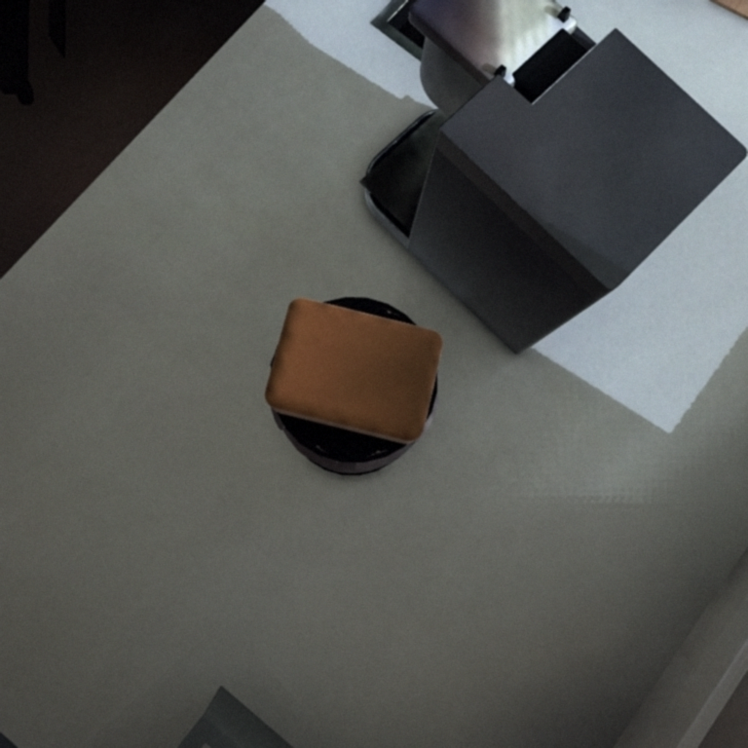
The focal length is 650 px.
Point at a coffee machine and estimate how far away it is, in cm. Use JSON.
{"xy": [544, 142], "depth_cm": 60.8}
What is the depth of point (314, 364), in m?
0.550
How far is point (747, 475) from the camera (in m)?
0.898
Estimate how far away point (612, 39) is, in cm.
62.6
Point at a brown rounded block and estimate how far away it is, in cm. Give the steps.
Position in the image: (314, 370)
Opposite edges: (276, 351), (432, 390)
Apparent size = sqrt((432 - 276)**2 + (390 - 351)**2) = 161 px
Real size ~ 13.6 cm
Distance from the camera = focal length * real size / apparent size = 650 * 13.6 / 161 = 54.9 cm
